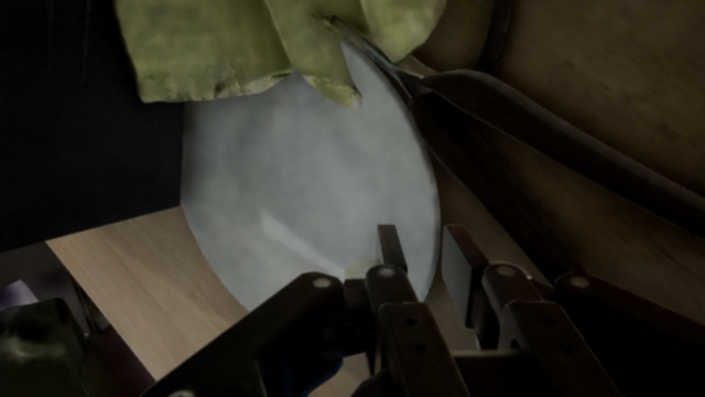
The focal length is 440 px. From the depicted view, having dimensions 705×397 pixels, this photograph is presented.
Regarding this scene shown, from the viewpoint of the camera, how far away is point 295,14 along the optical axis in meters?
0.17

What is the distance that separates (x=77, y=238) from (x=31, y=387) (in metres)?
0.48

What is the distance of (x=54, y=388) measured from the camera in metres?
0.76

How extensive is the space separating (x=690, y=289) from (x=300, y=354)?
0.13m

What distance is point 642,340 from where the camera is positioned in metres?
0.10

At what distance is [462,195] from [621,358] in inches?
3.26

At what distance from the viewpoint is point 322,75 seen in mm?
182

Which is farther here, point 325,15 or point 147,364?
point 147,364

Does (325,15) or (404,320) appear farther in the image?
(325,15)

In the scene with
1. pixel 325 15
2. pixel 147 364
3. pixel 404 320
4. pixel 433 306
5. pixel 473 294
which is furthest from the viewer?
pixel 147 364

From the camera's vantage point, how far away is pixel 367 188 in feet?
0.67

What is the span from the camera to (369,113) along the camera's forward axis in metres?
0.18

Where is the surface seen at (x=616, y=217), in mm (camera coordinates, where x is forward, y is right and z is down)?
(152, 91, 7)

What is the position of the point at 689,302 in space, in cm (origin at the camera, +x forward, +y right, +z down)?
(14.7, 11.2, 3.5)

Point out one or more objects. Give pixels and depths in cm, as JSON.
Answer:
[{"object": "black long utensil", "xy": [423, 89], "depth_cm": 16.4}]

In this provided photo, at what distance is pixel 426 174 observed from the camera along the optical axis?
0.17 meters

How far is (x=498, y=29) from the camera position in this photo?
0.15 m

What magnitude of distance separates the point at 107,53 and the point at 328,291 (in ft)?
0.49
